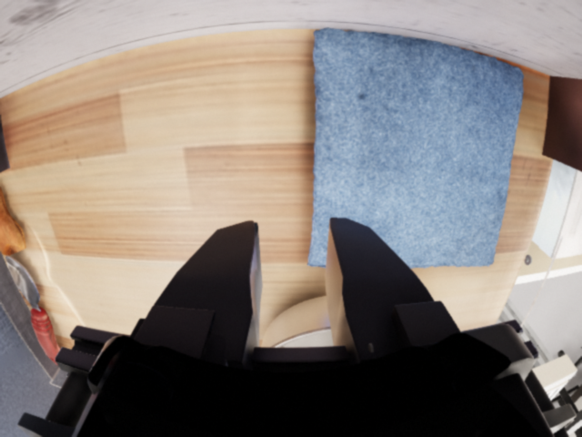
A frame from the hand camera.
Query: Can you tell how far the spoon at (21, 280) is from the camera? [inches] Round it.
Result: 6 inches
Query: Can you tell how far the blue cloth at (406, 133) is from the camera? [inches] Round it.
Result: 4 inches
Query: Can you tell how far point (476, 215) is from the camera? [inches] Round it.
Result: 5 inches
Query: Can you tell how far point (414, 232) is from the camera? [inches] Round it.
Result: 5 inches
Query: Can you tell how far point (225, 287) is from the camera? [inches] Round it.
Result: 2 inches
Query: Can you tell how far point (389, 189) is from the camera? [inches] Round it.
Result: 5 inches
